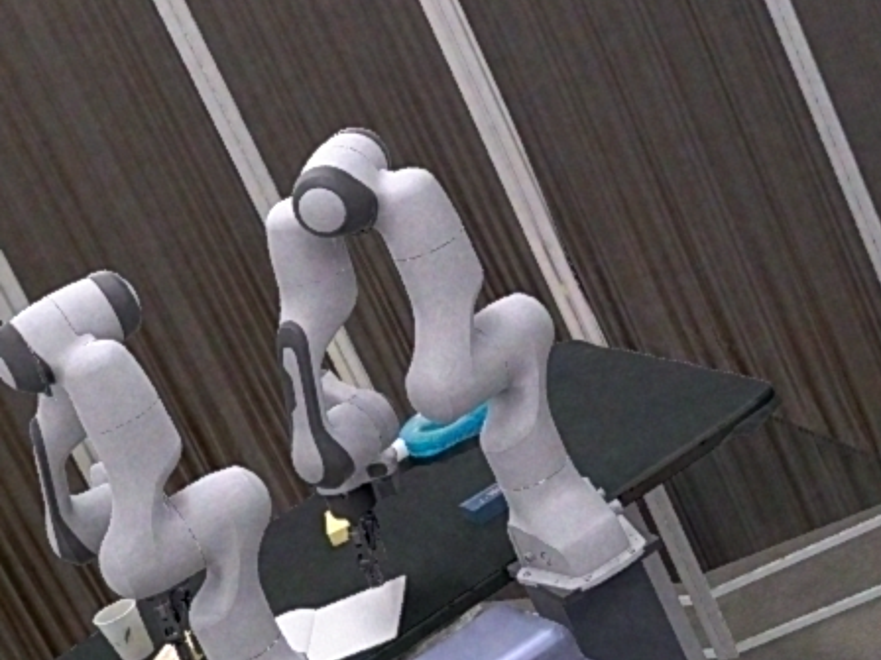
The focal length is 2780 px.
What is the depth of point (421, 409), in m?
3.960
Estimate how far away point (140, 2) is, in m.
5.058
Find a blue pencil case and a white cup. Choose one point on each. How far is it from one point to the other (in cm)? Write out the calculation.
Blue pencil case: pixel (486, 507), depth: about 438.8 cm
White cup: pixel (136, 643), depth: about 447.2 cm
Difference in the image plane: about 60.5 cm
Depth difference = 447.2 - 438.8 = 8.4 cm
Distance = sqrt(difference in the image plane^2 + depth difference^2) = sqrt(60.5^2 + 8.4^2) = 61.1 cm
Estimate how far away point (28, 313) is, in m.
3.823
